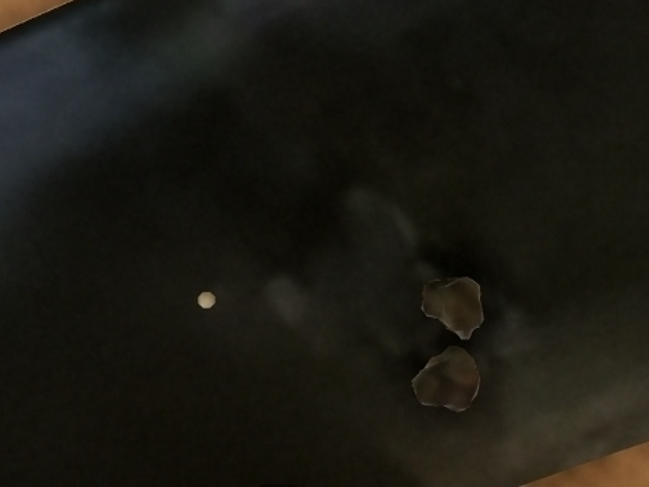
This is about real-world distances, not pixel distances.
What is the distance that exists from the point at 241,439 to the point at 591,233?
0.068m

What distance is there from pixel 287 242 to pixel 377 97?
2.8cm

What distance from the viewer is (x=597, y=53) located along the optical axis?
168 mm

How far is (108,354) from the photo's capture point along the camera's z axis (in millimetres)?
188

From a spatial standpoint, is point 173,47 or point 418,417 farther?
point 418,417

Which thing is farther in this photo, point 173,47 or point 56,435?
point 56,435

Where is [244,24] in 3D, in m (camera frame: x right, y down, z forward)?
(-0.012, -0.032, 0.165)

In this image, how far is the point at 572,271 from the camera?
7.16 inches

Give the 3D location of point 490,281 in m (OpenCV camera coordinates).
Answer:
(0.027, 0.006, 0.184)

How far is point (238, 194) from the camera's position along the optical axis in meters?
0.179

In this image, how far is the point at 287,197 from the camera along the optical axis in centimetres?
17.9

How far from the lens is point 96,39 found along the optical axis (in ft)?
0.540

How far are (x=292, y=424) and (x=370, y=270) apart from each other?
30mm

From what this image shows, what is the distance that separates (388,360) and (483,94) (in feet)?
0.156

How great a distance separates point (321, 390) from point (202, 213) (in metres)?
0.036

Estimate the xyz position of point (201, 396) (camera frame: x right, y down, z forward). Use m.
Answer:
(-0.020, 0.025, 0.191)

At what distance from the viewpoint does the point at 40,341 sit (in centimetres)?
18.6

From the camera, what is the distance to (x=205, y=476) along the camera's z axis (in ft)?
0.637

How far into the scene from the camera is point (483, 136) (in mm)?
175
